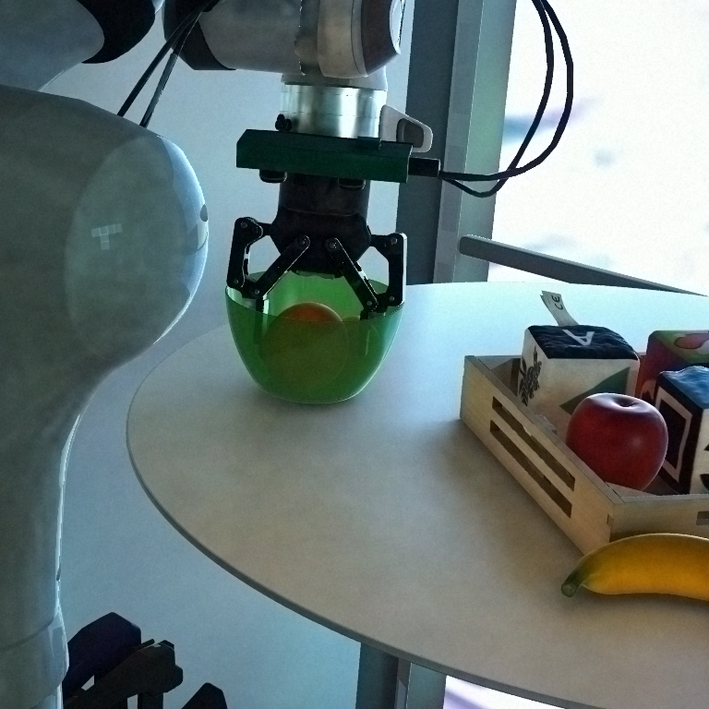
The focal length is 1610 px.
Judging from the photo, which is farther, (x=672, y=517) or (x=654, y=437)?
(x=654, y=437)

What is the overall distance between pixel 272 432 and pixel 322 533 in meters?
0.188

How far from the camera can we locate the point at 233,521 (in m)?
1.123

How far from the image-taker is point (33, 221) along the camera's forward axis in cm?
61.1

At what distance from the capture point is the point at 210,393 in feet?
4.465

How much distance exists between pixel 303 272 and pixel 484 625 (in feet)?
1.386

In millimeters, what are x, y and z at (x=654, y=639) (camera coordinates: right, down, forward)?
(188, 178, 1004)

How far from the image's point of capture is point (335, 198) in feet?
4.256

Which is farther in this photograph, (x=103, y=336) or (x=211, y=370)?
(x=211, y=370)

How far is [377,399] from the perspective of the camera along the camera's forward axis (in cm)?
137.8

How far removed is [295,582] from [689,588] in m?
0.256

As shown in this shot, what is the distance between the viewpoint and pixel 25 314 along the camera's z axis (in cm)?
62.4

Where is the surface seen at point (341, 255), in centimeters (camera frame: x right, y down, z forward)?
(-1.1, -8.1, 131.9)

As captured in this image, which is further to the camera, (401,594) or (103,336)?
(401,594)

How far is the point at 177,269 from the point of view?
637 millimetres

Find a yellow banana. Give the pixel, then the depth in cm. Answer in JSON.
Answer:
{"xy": [631, 558], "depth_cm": 104.1}

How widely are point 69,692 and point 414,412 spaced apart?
46.5 cm

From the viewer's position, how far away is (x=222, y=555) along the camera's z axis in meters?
1.071
